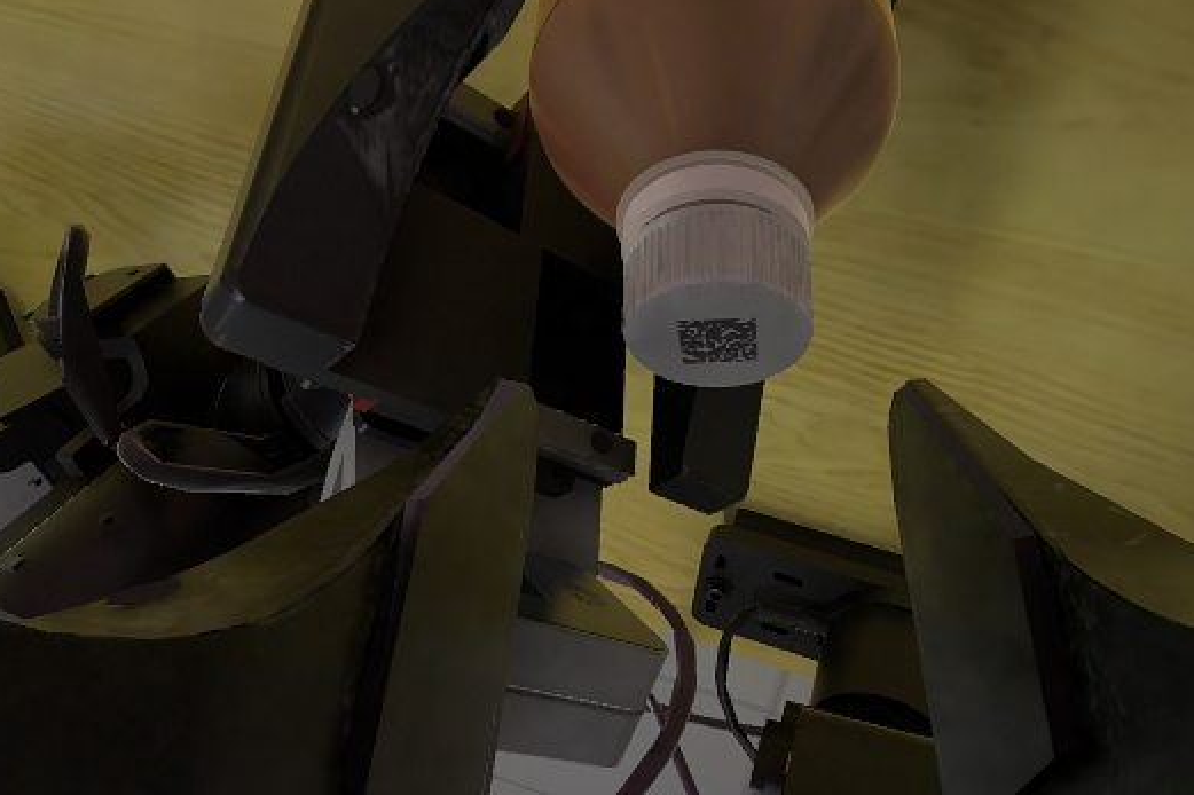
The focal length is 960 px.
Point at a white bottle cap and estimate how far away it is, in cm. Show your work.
Position in the image: (723, 287)
Endpoints: (623, 295), (811, 295)
Apparent size = 811 - 623 = 188 px
True size ≈ 2.7 cm
Distance from the camera = focal length * true size / apparent size = 960 * 2.7 / 188 = 13.8 cm
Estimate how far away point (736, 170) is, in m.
0.14
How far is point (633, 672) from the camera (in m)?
0.17
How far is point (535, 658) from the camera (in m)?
0.16
